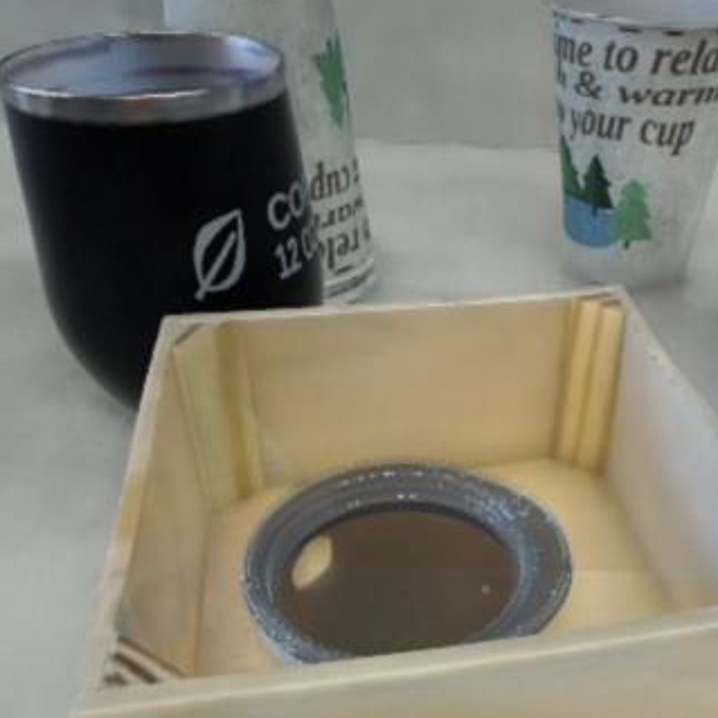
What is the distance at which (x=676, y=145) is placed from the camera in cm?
34.9

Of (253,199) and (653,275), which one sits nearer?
(253,199)

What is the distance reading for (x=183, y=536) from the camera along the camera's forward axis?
0.218 meters

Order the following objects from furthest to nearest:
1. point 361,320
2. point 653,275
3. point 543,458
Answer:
point 653,275, point 543,458, point 361,320

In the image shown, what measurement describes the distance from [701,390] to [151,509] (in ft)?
0.707

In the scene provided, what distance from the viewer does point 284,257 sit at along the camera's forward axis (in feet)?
0.911

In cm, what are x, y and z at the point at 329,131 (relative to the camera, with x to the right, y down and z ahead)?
(-0.9, -8.9, 36.2)

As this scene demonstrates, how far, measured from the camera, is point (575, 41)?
0.348 meters

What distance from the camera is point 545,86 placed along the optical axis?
550 millimetres

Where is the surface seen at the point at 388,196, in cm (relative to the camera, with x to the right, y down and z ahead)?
(1.9, -9.0, 50.1)

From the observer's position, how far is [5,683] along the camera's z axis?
0.222m

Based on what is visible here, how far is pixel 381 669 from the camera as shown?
13.7 cm

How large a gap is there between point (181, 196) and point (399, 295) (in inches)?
6.17

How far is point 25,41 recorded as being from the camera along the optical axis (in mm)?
618

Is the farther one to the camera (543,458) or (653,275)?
(653,275)

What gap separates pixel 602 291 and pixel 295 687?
0.517 ft

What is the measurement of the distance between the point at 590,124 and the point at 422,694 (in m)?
0.280
